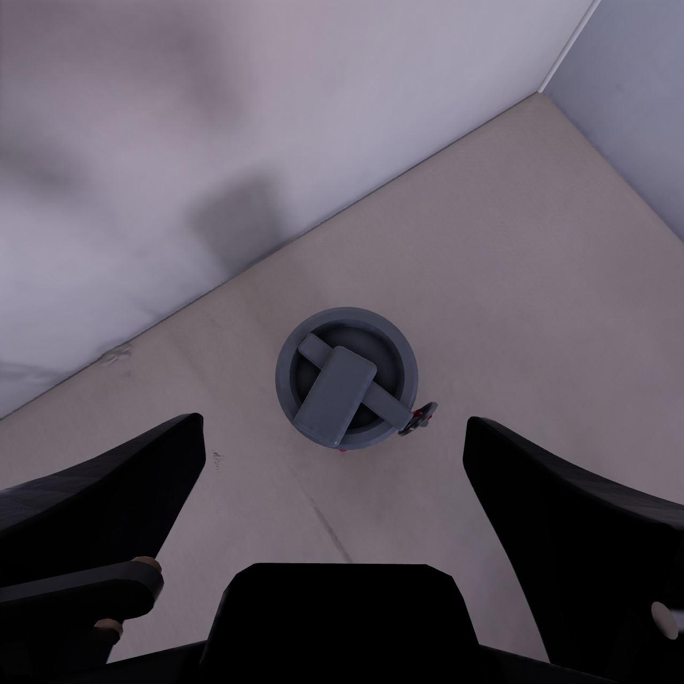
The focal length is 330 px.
the spot at pixel (x=388, y=534) depth (cm) = 29.2
range to the spot at pixel (x=149, y=527) (cm) = 8.9
distance camera to the spot at pixel (x=603, y=622) (cm) = 6.2
